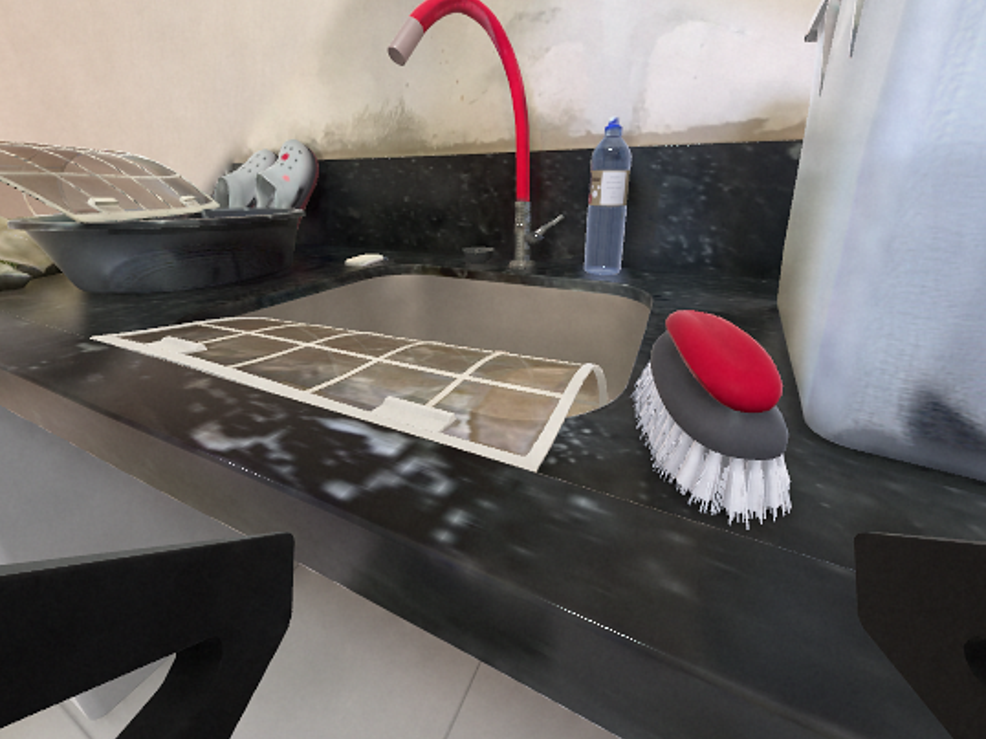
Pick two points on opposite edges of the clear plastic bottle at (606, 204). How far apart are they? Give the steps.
Physical span ~ 20.0 cm
Edges: (600, 274), (613, 135)
Span in pixels = sqrt((613 - 600)**2 + (274 - 135)**2) = 140 px
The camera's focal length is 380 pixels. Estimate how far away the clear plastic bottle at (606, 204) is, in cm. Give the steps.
Depth = focal length * physical span / span in pixels = 380 * 20.0 / 140 = 54.3 cm
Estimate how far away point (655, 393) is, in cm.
21.6
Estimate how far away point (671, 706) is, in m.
0.098
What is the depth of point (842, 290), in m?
0.186
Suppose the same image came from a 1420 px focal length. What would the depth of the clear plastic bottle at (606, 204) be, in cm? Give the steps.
Depth = focal length * physical span / span in pixels = 1420 * 20.0 / 140 = 202.9 cm
